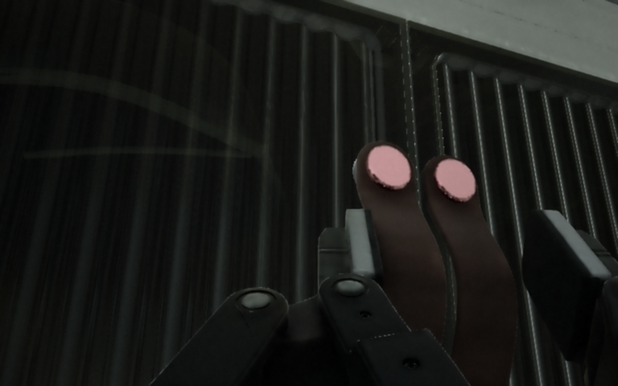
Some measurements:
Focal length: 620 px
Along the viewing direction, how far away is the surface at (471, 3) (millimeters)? approx. 243 mm
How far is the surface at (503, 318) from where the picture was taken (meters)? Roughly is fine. approx. 0.17 m
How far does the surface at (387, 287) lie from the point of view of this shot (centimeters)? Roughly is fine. approx. 16 cm
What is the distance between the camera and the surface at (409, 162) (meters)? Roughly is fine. approx. 0.20 m
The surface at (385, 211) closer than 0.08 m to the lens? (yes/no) no
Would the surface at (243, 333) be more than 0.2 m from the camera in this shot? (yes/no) no
